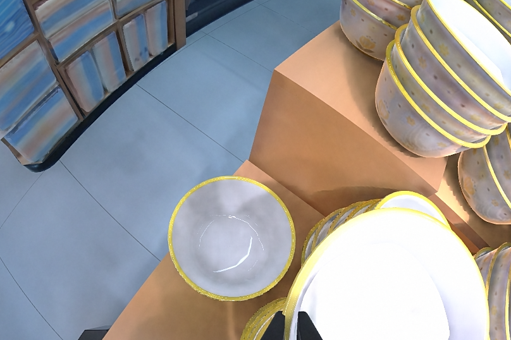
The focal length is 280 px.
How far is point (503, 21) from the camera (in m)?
0.169
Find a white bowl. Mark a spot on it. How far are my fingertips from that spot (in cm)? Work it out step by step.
Where the fingertips would meet: pixel (291, 322), depth ≈ 10.2 cm
White bowl: pixel (237, 246), depth ≈ 30.6 cm
Forward = object depth - fingertip depth = 30.6 - 10.2 = 20.4 cm
Right of the fingertips ≈ -5.4 cm
Down from the fingertips ≈ 0.5 cm
Distance = √(forward² + right² + down²) = √(20.4² + (-5.4)² + 0.5²) = 21.1 cm
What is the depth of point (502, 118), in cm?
14.2
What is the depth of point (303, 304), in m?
0.123
